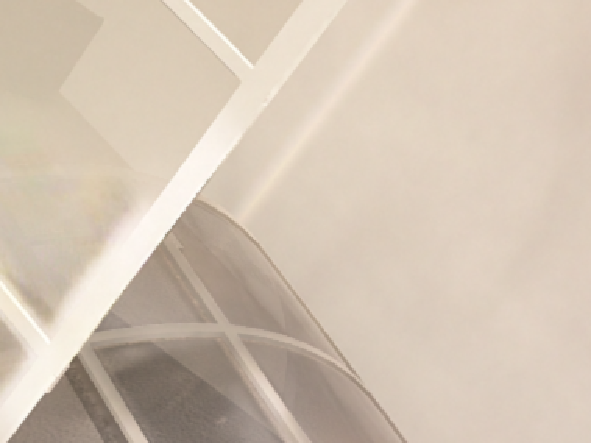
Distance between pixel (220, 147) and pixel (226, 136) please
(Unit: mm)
3 mm
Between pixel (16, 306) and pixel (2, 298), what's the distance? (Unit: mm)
6 mm
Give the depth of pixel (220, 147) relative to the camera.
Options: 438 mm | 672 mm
672 mm
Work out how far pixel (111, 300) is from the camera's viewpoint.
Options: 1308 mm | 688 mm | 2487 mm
688 mm
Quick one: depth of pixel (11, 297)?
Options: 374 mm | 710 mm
710 mm
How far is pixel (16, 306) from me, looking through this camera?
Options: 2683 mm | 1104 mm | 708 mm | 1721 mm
708 mm
